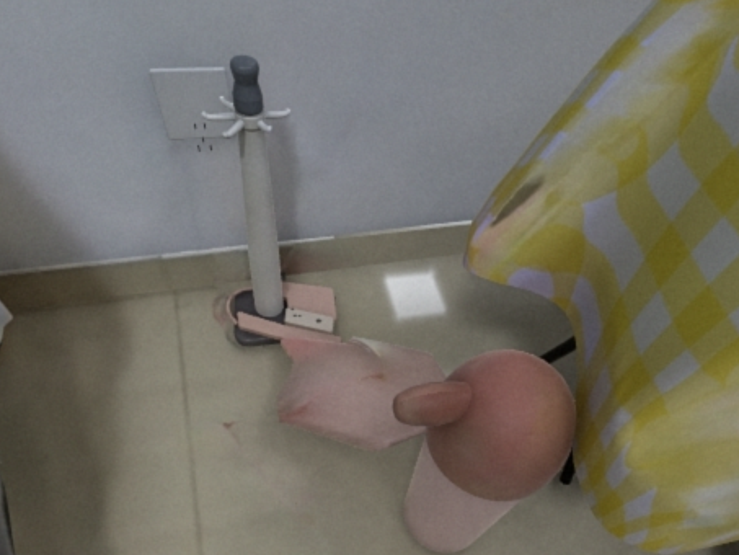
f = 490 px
(1) Which one is deeper in the image, the pink rounded cylinder at (522, 441) or the spot at (227, 175)?
Solution: the spot at (227, 175)
(2) Depth-wise, the spot at (348, 22) or the light grey pole stand at (255, 325): which comes first?
Solution: the spot at (348, 22)
(3) What's the camera's distance to the spot at (17, 149)?
Solution: 27.7 in
(4) Based on this photo, what's the distance between the light grey pole stand at (255, 325) and the pink rounded cylinder at (522, 441)?
Solution: 21.4 in
(5) does the spot at (93, 203) sit further than 16 in away from the lens
Yes or no?
Solution: yes
